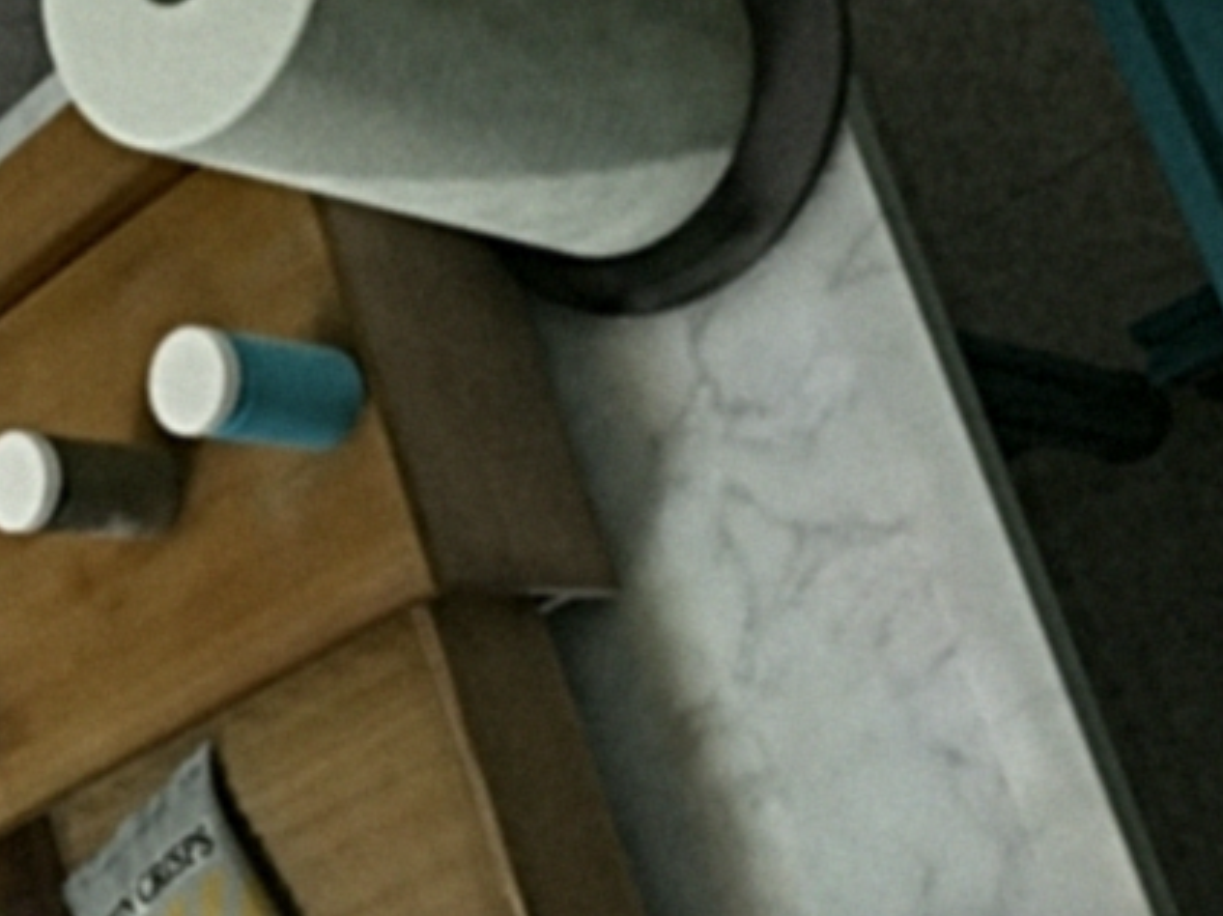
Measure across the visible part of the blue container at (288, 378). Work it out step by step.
True size ≈ 4.2 cm
Edge pixels: (282, 445), (292, 342)
Size in pixels = √((292 - 282)² + (445 - 342)²) = 103 px
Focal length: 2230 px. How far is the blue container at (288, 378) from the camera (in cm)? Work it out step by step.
Depth = focal length × true size / size in pixels = 2230 × 4.2 / 103 = 90.9 cm
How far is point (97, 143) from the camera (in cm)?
103.2
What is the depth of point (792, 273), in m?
0.96
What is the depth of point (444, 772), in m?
1.03
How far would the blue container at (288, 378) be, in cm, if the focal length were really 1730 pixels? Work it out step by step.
Depth = focal length × true size / size in pixels = 1730 × 4.2 / 103 = 70.5 cm
